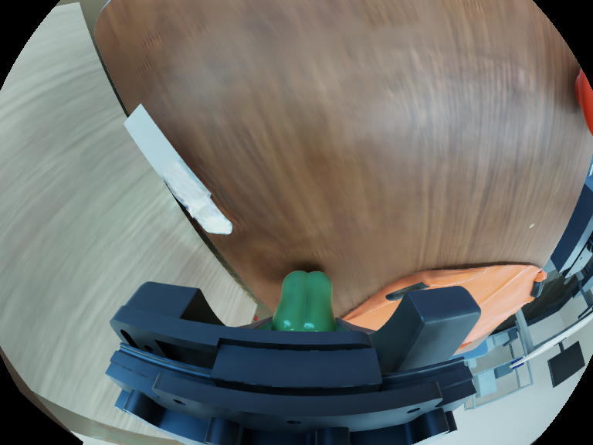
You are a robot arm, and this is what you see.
The z-distance from the camera to the spot at x=302, y=134 is 10.3 centimetres.
The distance from the camera to the spot at x=144, y=215 is 11.4 centimetres.
From the lens, the spot at x=444, y=111 is about 8.3 centimetres away.
From the look of it, the spot at x=317, y=39 is 7.2 centimetres from the camera.
The distance between the lens and the spot at x=73, y=271 is 6.7 centimetres.
Along the camera's viewing axis, the spot at x=307, y=29 is 6.9 centimetres out.
